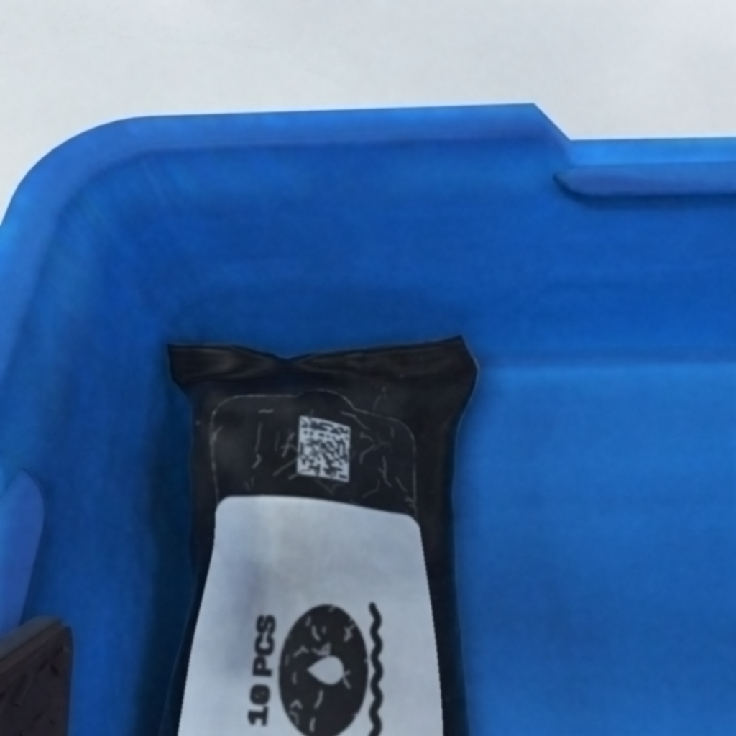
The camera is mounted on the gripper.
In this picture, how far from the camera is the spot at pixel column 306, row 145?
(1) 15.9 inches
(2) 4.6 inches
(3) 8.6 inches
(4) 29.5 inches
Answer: 2
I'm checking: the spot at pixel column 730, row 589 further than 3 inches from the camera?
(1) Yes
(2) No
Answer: 1
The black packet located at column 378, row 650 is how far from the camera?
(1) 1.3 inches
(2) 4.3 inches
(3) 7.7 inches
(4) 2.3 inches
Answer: 2
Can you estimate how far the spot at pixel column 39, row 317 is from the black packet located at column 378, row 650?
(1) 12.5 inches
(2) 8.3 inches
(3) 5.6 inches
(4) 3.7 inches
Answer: 4
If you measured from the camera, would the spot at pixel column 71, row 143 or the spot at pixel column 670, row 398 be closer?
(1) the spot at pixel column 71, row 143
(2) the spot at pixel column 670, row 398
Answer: 1
